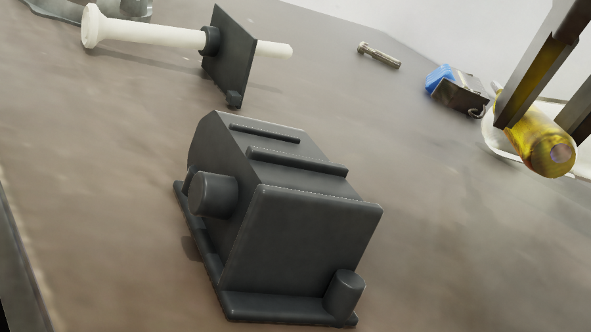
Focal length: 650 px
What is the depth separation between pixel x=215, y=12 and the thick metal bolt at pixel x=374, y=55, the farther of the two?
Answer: 0.223 meters.
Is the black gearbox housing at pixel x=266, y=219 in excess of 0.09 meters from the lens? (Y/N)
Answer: Y.
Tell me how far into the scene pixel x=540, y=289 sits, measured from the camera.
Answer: 0.243 meters.
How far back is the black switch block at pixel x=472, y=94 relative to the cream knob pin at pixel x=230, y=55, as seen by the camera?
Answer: 0.176 meters.
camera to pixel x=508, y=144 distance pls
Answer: 0.393 meters.
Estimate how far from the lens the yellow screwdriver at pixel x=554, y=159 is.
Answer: 0.208 meters.
